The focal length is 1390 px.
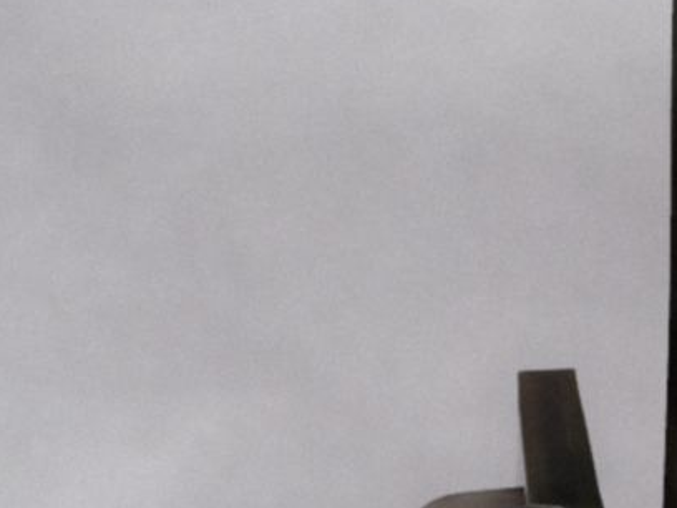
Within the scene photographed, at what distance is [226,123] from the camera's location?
199mm

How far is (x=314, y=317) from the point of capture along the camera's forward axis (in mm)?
199

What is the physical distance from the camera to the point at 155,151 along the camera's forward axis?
0.20m

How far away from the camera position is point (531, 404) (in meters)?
0.15

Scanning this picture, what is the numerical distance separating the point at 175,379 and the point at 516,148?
0.06 meters

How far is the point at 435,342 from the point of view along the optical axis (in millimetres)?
197

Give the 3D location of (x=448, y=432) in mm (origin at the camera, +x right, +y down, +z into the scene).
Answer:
(16, 26, 197)

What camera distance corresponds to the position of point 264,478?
202 mm

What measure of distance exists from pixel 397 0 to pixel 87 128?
4.8 centimetres

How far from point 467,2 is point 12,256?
0.07 m

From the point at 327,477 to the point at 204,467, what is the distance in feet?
0.06

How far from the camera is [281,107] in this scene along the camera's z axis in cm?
19.7

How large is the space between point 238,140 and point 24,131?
3.1cm

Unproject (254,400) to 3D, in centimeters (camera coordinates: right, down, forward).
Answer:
(-1.2, 2.1, 20.1)

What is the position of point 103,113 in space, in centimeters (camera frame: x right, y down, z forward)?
(-3.3, -2.0, 20.1)

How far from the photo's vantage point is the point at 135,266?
202 millimetres

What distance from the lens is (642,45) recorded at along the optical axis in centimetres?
18.8

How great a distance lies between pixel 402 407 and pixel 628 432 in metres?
0.03
